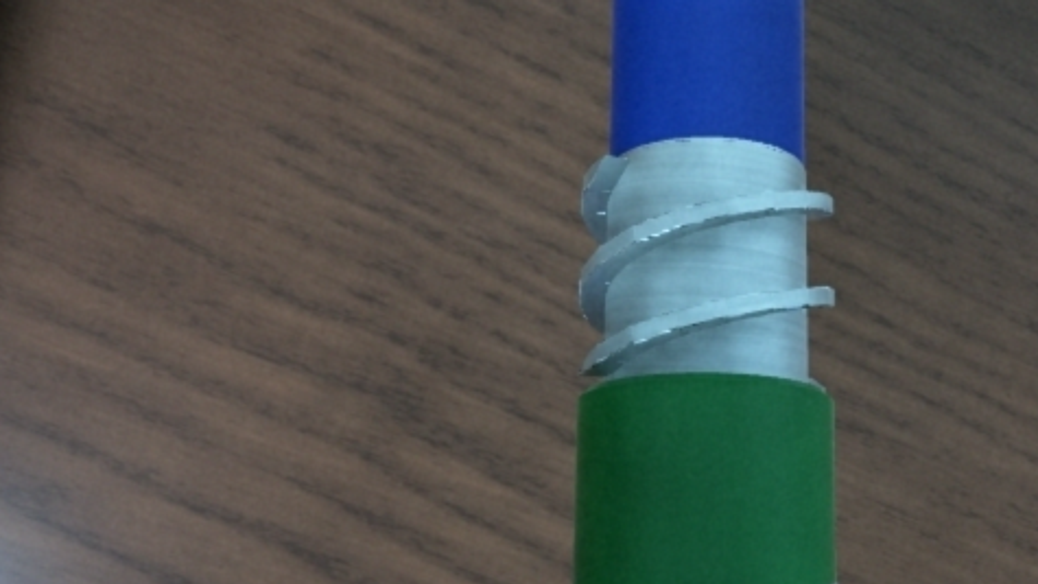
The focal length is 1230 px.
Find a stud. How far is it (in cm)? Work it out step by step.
Position in the image: (728, 550)
Edges: (584, 393), (826, 393)
Span in pixels = 826 - 584 = 242 px
Physical span ≈ 1.8 cm
Depth = focal length × physical span / span in pixels = 1230 × 1.8 / 242 = 9.1 cm
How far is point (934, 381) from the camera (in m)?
0.25
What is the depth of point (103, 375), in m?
0.22
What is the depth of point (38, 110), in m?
0.21
